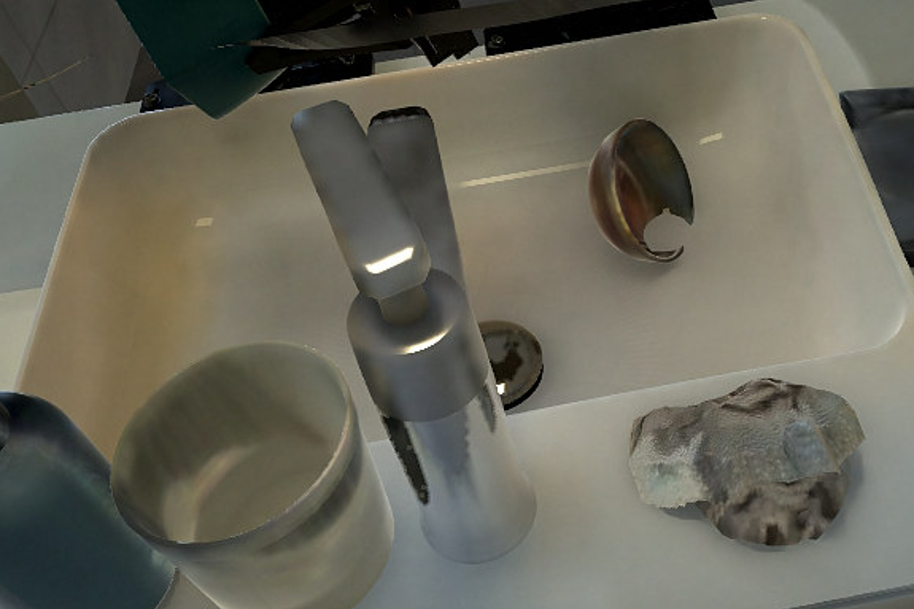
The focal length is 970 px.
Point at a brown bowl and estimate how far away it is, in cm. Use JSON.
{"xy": [639, 186], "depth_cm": 67.6}
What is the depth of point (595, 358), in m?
0.606
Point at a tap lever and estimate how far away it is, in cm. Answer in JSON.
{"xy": [345, 166], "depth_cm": 34.0}
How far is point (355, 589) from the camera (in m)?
0.404
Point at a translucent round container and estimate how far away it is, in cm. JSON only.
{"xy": [248, 457], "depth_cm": 43.8}
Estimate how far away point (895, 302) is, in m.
0.514
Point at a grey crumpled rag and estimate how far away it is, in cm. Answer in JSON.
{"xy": [774, 460], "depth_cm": 39.9}
